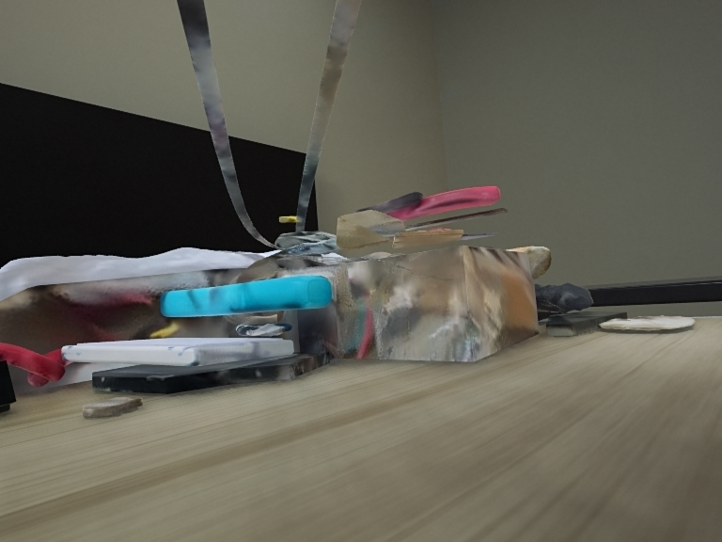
Guess how far the small beige chunk near (115, 406) is from the lens. I need it in m.

From the lens, the small beige chunk near (115, 406) is about 0.163 meters away.

From where the camera stands, is the bright blue bar near (307, 290) or pixel (254, 34) closer?

The nearer to the camera, of the bright blue bar near (307, 290) and pixel (254, 34), is the bright blue bar near (307, 290).

Need to know the nearer one: pixel (2, 26) or pixel (124, 352).

Between pixel (2, 26) and pixel (124, 352), the one more in the foreground is pixel (124, 352).

